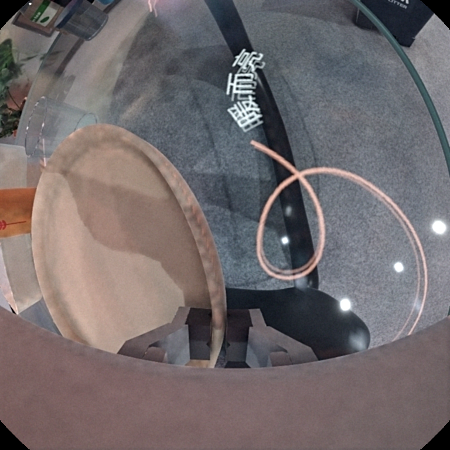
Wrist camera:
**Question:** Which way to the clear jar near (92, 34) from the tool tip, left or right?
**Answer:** left

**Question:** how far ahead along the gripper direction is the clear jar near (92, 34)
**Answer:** 105 mm

